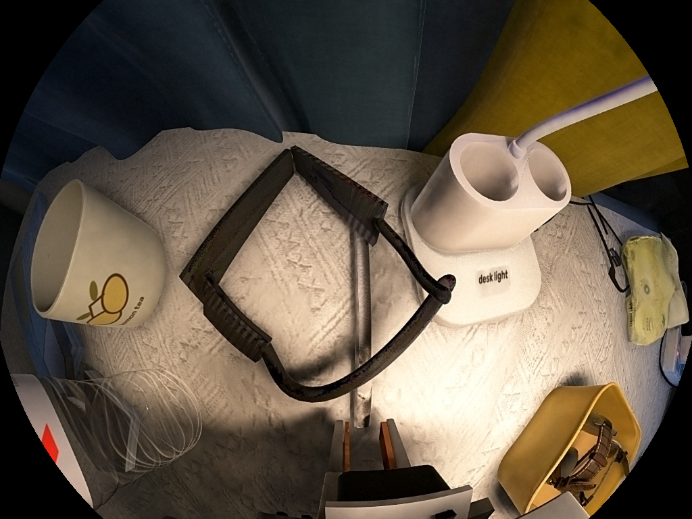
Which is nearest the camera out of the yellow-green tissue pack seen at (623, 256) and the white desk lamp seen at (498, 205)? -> the white desk lamp
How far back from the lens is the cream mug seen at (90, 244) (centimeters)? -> 7.7 cm
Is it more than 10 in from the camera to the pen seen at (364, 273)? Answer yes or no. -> no
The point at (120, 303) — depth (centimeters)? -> 10.5 cm
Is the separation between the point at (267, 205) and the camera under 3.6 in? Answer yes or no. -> no
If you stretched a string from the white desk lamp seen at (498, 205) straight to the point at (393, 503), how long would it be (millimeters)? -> 110 mm
